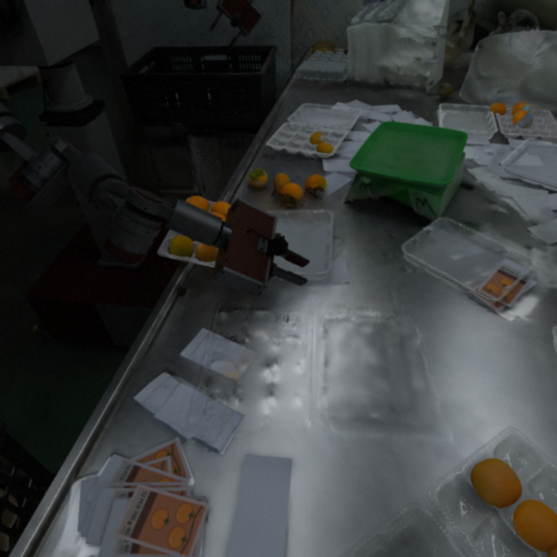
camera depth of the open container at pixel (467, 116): 1.336 m.
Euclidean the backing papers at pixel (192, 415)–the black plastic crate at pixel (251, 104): 1.403 m.
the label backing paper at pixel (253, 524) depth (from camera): 0.477 m.
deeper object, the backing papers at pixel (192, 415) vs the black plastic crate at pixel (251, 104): The black plastic crate.
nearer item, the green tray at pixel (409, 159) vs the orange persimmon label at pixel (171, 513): The orange persimmon label.
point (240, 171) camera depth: 1.084 m.
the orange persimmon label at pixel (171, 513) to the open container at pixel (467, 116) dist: 1.409 m.
